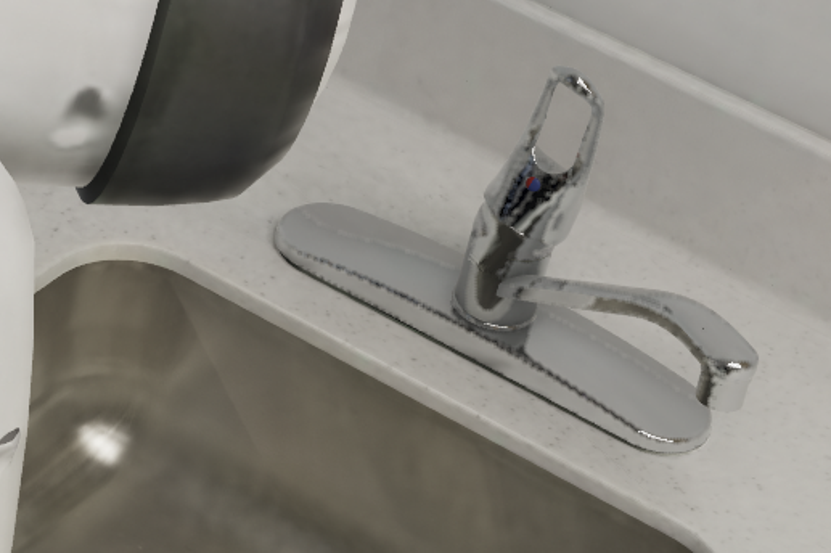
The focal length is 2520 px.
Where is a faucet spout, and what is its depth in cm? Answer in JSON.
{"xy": [735, 372], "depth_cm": 108.5}
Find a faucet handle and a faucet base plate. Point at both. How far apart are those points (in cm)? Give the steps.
Faucet handle: at (537, 206), depth ≈ 124.1 cm
Faucet base plate: at (653, 412), depth ≈ 126.4 cm
Offset across the image ≈ 11.8 cm
Depth offset = 126.4 - 124.1 = 2.3 cm
Total distance = √(offset across the image² + depth offset²) = √(11.8² + 2.3²) = 12.0 cm
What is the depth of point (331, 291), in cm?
130.7
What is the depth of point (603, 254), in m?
1.388
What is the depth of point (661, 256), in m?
1.398
